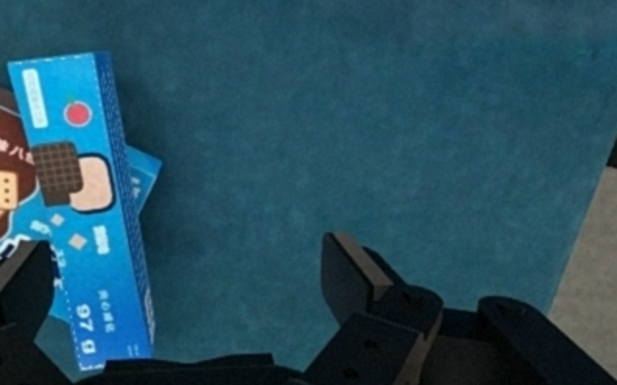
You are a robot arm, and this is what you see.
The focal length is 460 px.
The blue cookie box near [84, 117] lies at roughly 0.257 m from the camera.
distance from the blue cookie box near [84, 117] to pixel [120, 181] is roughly 0.047 m
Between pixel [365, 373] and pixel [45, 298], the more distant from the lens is pixel [45, 298].
